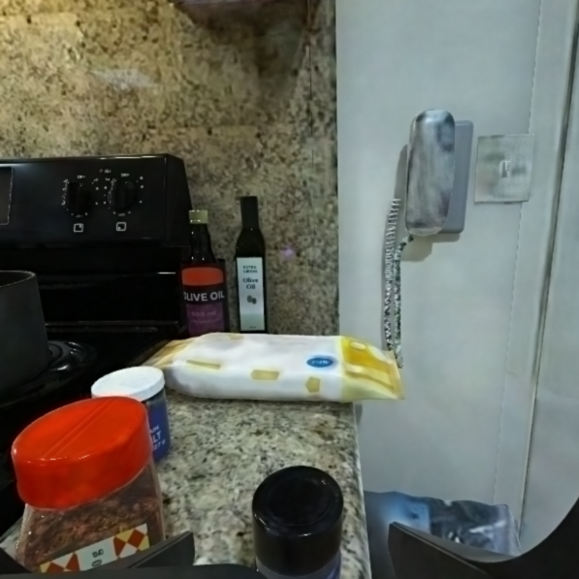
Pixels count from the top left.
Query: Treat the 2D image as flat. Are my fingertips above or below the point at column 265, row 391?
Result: Below
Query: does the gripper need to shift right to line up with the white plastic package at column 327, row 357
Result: Yes
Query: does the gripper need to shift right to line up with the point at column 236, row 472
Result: No
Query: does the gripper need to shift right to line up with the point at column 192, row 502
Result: No
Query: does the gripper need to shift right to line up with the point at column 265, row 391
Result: No
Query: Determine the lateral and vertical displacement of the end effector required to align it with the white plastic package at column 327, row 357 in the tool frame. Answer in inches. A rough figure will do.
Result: Right 2 inches, then down 4 inches
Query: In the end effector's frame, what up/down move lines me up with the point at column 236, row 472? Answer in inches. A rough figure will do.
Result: Down 5 inches
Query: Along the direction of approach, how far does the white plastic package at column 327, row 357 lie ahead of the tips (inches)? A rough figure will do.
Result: 13 inches
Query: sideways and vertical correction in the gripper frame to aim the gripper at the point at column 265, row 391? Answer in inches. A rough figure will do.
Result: Left 1 inch, then down 5 inches
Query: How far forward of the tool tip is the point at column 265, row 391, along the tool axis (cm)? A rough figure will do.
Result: 30 centimeters
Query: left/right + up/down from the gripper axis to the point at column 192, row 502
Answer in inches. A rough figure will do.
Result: Left 3 inches, then down 5 inches
